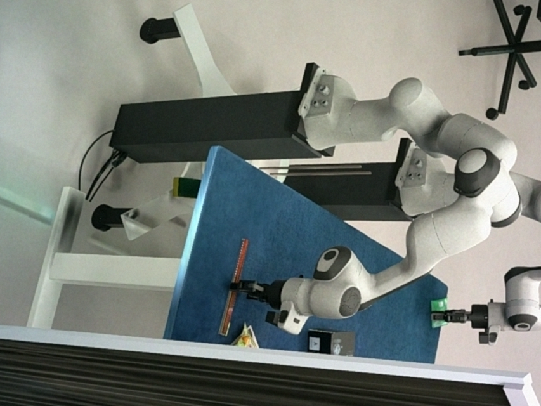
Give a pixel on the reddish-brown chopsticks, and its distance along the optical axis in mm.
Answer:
[227,318], 2753 mm

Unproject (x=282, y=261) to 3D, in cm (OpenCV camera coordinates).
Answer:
(3.2, 15.2, 293.3)

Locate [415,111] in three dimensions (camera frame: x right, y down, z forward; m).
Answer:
(0.353, -0.221, 2.720)

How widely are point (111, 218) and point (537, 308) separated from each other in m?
1.28

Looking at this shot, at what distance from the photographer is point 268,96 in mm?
3075

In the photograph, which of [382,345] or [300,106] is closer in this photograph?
[300,106]

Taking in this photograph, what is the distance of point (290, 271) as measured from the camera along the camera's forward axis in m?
2.96

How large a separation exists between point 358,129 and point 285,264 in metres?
0.40

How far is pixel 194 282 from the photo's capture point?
8.771ft

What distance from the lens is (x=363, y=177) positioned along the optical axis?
3.42 meters

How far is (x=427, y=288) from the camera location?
137.34 inches

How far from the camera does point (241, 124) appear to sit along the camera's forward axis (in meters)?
3.10

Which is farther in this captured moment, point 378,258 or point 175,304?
point 378,258

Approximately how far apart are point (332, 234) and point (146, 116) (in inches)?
27.37

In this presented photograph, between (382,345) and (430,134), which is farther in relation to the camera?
(382,345)

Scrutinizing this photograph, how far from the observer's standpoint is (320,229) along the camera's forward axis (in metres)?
3.06

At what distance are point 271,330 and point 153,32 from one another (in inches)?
42.96

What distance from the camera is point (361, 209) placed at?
11.255 ft
